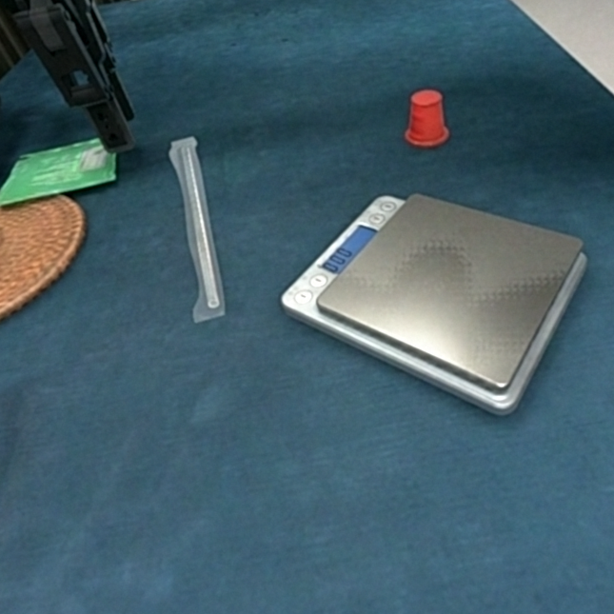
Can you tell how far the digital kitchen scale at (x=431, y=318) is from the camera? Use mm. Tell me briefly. Depth: 213 millimetres.
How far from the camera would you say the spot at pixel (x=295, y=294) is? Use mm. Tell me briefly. Looks like 251 millimetres.
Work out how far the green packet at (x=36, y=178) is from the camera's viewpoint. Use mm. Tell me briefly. That's 385 millimetres.
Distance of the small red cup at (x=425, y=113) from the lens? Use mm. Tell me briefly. I'd estimate 327 millimetres.
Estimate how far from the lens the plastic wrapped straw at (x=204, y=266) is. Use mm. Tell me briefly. 285 millimetres, roughly.
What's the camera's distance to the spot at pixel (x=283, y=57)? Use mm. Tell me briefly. 503 millimetres, roughly.
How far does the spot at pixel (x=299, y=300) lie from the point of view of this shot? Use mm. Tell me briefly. That's 248 millimetres.
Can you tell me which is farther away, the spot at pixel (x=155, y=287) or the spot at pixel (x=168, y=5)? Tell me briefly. Farther: the spot at pixel (x=168, y=5)
